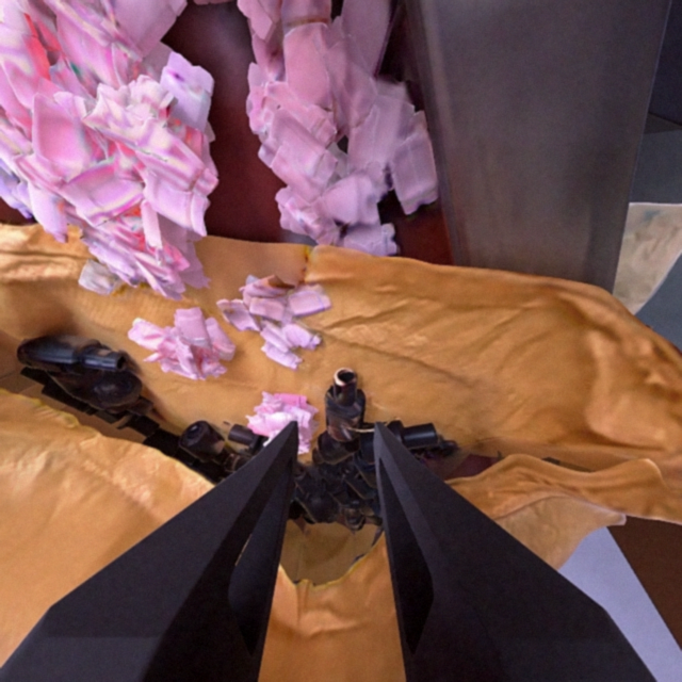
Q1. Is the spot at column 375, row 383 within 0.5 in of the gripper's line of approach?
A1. No.

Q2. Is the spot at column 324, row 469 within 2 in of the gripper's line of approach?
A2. No.

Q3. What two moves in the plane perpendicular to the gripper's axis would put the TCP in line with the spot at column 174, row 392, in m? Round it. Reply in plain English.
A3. The in-plane displacement from the gripper axis to the spot at column 174, row 392 amounts to 0.14 m to the left and 0.04 m down.

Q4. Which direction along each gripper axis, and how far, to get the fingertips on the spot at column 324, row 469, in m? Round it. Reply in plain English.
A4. Measured from the fingertips in gripper coordinates, the spot at column 324, row 469 lies 0.01 m to the left, 0.11 m down and 0.07 m forward.

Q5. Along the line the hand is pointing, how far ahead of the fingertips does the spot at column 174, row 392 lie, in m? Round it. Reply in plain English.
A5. To be level with the spot at column 174, row 392, the gripper must still advance 0.08 m.

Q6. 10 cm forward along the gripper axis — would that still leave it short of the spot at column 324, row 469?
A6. No.

